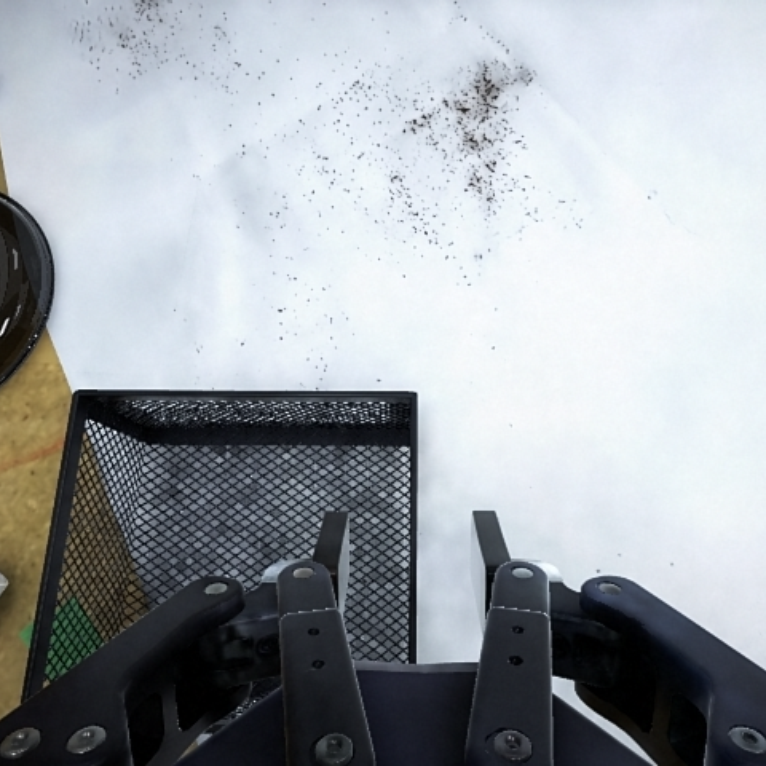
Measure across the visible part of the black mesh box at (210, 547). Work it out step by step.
True span ≈ 12.6 cm
Opposite edges: (46, 547), (416, 547)
Span in the image = 416 - 46 = 370 px
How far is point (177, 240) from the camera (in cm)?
28.8
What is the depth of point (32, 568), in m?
0.244
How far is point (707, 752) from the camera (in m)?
0.095
